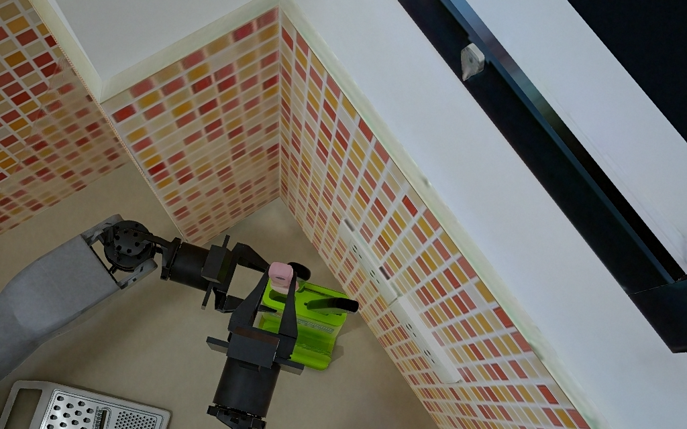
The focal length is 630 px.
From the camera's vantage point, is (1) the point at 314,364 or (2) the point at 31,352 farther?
(1) the point at 314,364

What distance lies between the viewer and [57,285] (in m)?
0.80

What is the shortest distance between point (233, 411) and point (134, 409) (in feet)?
1.52

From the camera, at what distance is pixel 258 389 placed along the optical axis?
2.078ft

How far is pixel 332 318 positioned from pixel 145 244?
272mm

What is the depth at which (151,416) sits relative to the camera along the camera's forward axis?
100.7 cm

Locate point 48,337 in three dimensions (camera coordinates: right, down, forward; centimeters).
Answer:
(-37.9, 15.8, 81.3)

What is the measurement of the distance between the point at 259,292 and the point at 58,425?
1.746 ft

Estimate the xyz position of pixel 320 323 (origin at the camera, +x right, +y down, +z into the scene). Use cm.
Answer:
(-3.3, 15.4, 89.3)

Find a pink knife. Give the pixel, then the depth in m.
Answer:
[283, 275], 0.656 m

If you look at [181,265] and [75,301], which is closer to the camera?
[75,301]

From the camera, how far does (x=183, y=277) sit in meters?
0.86

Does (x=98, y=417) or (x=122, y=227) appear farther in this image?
(x=98, y=417)

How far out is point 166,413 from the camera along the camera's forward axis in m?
1.01

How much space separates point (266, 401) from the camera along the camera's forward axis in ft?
2.10

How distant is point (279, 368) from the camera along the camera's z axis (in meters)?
0.66

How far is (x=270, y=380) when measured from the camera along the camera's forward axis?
64.4cm

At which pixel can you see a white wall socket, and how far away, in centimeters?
[353,241], 79.7 centimeters

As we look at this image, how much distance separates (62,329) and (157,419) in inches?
10.57
